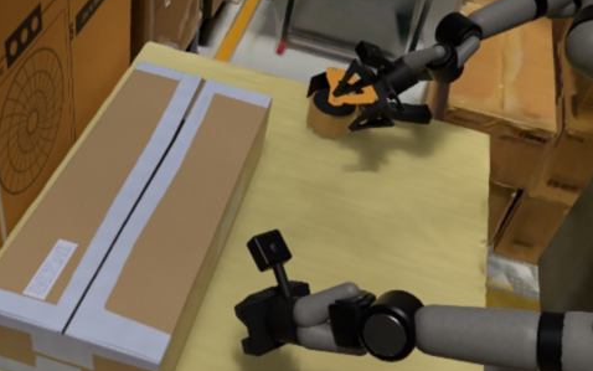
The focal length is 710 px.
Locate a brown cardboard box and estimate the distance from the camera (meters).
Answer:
(158, 252), 0.998 meters

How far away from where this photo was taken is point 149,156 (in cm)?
113.4

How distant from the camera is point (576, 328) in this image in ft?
2.210

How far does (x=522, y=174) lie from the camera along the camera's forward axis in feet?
6.165

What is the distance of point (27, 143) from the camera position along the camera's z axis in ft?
3.756

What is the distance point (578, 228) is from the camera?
1152mm

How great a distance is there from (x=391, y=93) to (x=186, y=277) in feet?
1.656

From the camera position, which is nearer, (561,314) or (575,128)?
(561,314)

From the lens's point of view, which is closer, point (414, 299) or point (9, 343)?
point (414, 299)

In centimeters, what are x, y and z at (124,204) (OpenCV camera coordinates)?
(-25.8, 2.8, 105.2)

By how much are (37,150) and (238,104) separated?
35.9 cm

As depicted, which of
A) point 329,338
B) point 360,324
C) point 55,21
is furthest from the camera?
point 55,21

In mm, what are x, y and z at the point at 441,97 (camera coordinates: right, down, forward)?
(395, -242, 1972)

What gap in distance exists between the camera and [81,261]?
37.88 inches

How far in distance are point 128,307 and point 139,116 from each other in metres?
0.397

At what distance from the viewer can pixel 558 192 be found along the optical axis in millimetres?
1907

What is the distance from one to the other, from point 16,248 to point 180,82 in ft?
1.525

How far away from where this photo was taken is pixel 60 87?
1227 millimetres
